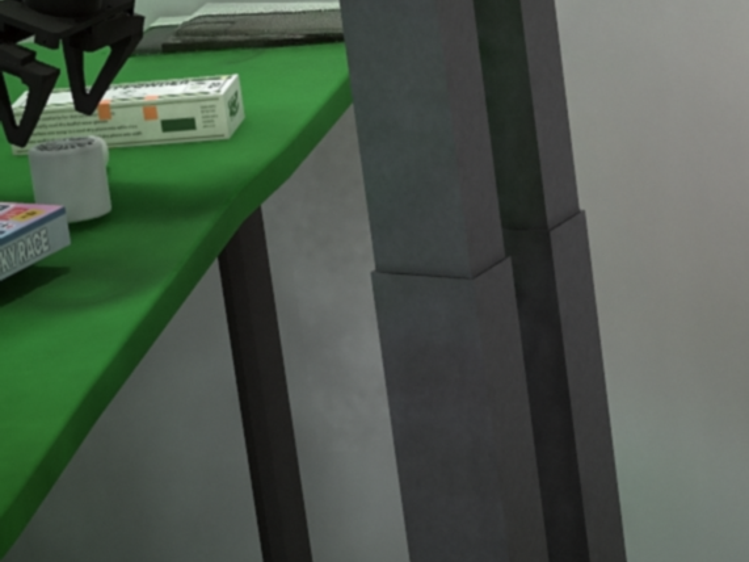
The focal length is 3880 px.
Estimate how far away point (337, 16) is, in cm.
333.8
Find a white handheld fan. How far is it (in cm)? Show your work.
Location: (62, 181)
Endpoints: (66, 138), (78, 221)
Apparent span = √((78 - 66)² + (221 - 138)²) = 84 px
Physical span ≈ 6.6 cm
Distance from the camera = focal length × physical span / apparent span = 3880 × 6.6 / 84 = 304.9 cm
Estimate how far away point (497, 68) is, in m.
2.437
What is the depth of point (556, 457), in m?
2.504
